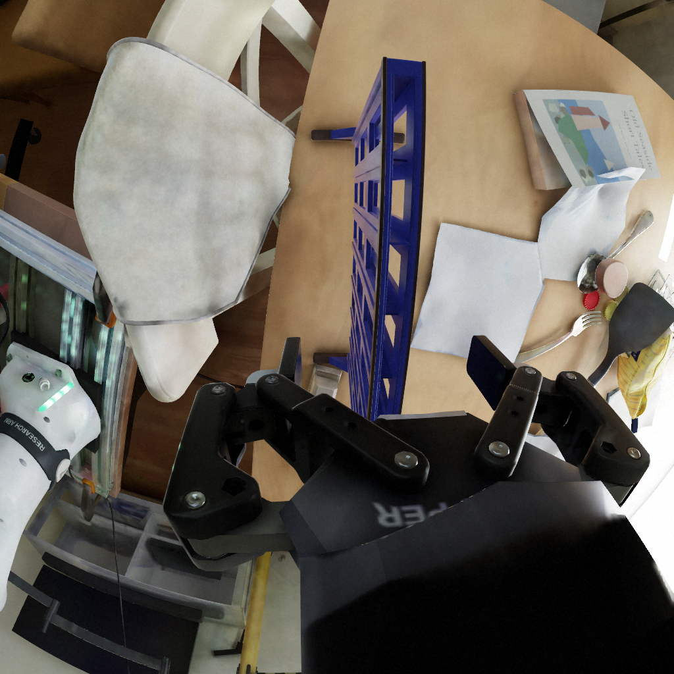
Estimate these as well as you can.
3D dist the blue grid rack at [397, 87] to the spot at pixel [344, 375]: 36 cm
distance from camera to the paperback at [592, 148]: 27 cm
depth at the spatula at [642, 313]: 36 cm
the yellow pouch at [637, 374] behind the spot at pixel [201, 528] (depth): 31 cm
